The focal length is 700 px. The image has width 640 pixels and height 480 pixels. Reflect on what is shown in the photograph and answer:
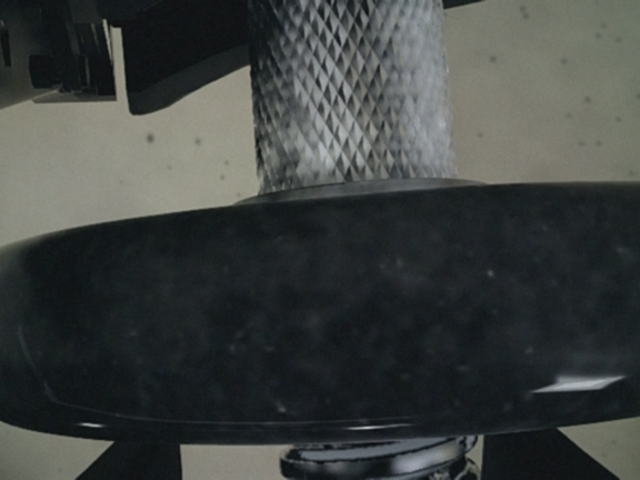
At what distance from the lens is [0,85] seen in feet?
0.290

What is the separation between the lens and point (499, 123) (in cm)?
20.5

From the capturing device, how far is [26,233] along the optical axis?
0.298 metres

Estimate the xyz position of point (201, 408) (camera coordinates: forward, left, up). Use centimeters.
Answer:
(4.4, 0.8, -1.1)

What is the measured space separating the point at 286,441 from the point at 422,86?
49mm

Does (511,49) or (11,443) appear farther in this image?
(11,443)

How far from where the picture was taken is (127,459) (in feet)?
0.326

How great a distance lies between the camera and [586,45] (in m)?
0.191

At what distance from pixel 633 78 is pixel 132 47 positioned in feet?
0.470

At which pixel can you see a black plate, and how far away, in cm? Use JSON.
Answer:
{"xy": [170, 303], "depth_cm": 4.5}

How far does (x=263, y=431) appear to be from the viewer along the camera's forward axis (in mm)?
44

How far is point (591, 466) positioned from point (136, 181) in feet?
0.690

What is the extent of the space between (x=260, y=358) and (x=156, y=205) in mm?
230

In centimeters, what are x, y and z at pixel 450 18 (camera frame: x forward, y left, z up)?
(20.6, -3.8, 6.5)

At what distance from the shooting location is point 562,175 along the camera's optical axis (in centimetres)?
19.9

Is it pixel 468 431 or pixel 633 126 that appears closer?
pixel 468 431

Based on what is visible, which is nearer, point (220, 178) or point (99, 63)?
point (99, 63)

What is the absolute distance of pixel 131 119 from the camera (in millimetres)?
263
